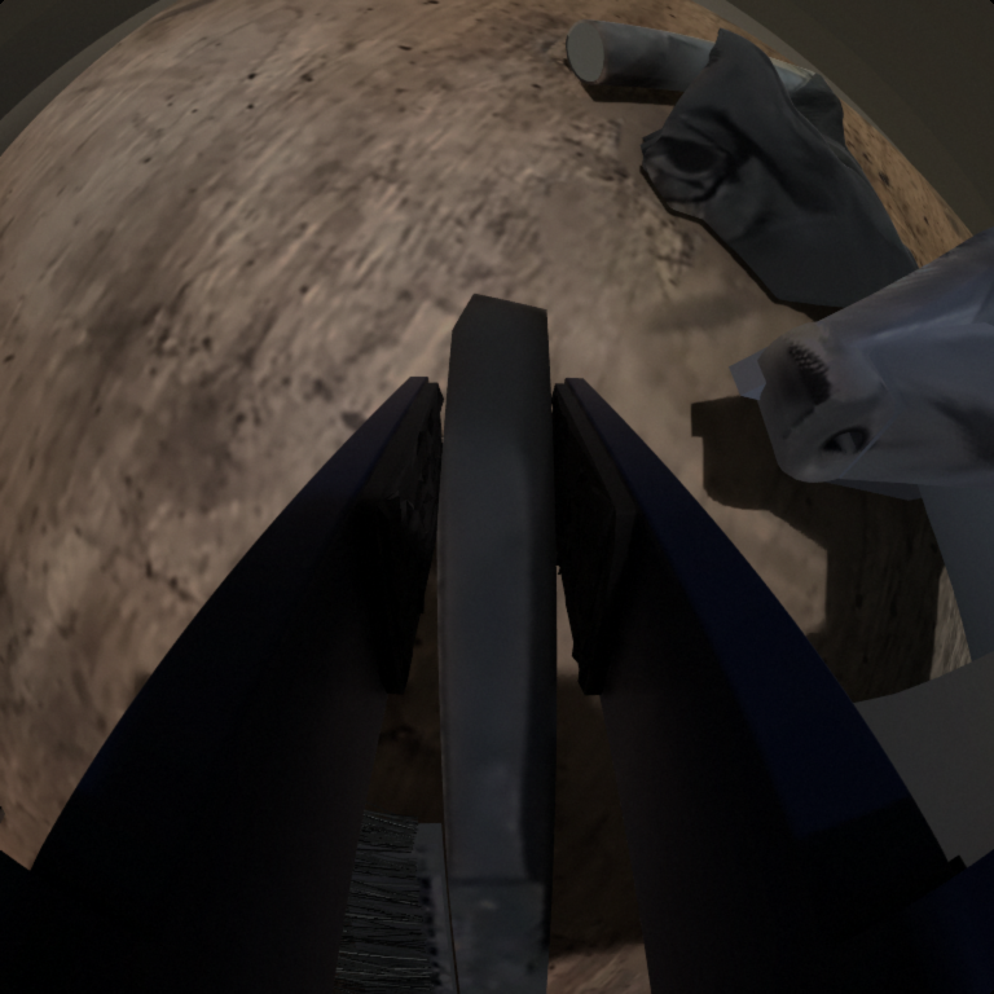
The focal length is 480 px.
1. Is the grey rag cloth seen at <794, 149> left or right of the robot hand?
Confirmed: right.
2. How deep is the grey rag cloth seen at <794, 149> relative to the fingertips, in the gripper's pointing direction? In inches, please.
Looks like 2.7 inches.
